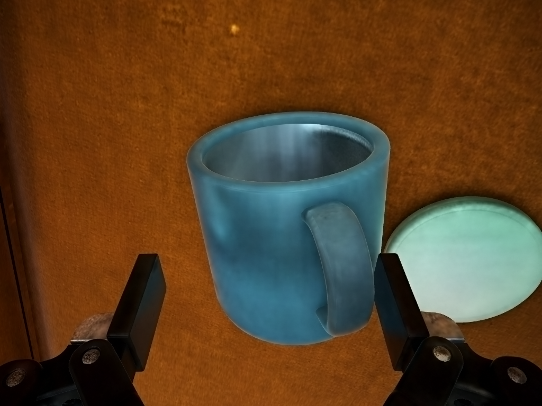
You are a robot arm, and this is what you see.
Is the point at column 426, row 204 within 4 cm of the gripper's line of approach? No.
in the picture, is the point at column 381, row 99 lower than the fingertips No.
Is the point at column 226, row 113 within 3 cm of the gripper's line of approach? No.
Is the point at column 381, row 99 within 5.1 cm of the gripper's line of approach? No.
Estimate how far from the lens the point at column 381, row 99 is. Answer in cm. 17.5 cm.
